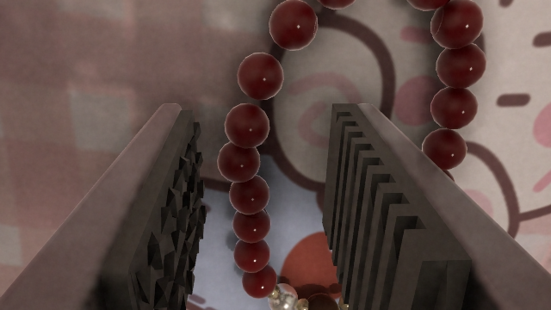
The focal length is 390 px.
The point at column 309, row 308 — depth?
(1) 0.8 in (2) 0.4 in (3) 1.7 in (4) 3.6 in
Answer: (4)
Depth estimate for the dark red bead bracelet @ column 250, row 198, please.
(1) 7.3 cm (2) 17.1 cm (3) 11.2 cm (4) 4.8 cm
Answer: (1)
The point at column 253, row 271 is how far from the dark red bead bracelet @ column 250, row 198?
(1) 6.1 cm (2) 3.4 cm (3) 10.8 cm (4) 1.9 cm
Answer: (4)
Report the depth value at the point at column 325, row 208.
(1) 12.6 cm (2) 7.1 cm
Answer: (2)
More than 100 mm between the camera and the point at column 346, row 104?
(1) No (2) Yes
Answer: (1)
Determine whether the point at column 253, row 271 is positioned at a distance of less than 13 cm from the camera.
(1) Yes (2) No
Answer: (1)
